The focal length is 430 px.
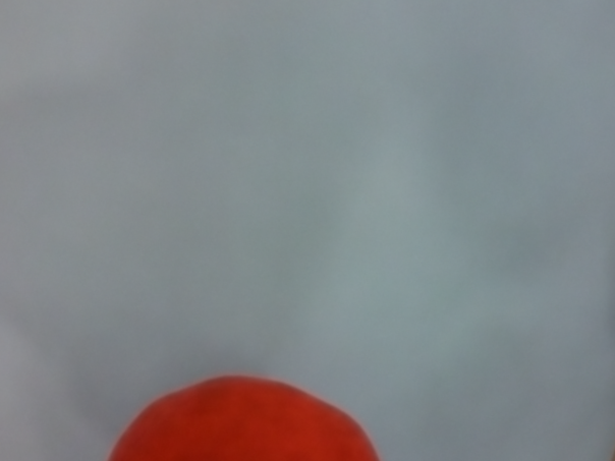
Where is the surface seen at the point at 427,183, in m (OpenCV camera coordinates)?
(0.064, -0.025, 0.222)

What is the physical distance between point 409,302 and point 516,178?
0.095 metres

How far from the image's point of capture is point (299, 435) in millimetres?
85

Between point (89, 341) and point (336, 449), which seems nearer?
point (336, 449)

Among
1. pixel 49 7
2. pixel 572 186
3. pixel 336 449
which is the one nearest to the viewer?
pixel 336 449

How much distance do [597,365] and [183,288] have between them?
0.276m

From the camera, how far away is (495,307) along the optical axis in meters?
0.231

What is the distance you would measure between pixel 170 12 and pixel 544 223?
0.242m

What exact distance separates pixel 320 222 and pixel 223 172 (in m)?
0.055

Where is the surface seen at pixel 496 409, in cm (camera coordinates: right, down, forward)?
(12.1, 11.0, 23.6)

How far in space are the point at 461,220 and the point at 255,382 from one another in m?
0.163

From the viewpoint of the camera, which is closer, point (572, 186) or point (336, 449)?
point (336, 449)

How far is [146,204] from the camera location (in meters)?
0.208

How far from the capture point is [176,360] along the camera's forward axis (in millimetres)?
215

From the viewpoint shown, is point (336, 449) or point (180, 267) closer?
point (336, 449)

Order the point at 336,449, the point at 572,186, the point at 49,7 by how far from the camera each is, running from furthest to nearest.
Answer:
the point at 572,186 > the point at 49,7 > the point at 336,449

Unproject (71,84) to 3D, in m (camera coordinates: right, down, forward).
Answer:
(-0.126, -0.081, 0.200)

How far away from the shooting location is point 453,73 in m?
0.219

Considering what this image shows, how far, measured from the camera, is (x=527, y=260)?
231 mm

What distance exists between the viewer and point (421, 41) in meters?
0.217

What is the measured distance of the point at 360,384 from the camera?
0.226m

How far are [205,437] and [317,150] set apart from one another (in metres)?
0.160

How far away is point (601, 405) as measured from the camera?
247mm
